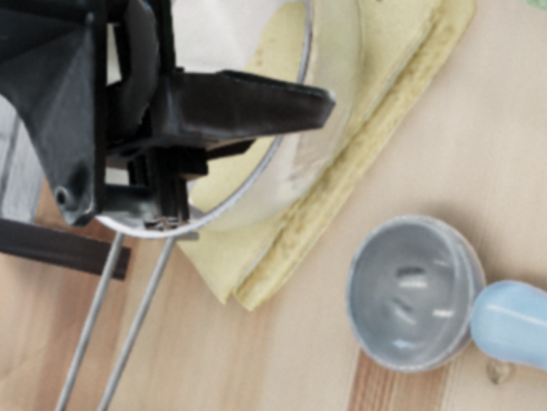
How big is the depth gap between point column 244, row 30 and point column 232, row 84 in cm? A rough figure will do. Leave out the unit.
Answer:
12
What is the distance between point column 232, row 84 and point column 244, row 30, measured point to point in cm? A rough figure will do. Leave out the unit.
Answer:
12
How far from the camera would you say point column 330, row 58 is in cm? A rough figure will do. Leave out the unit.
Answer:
45
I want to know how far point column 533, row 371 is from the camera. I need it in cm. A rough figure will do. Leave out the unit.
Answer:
42
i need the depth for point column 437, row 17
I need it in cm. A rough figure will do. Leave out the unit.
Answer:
45
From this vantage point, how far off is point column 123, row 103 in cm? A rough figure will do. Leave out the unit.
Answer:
36
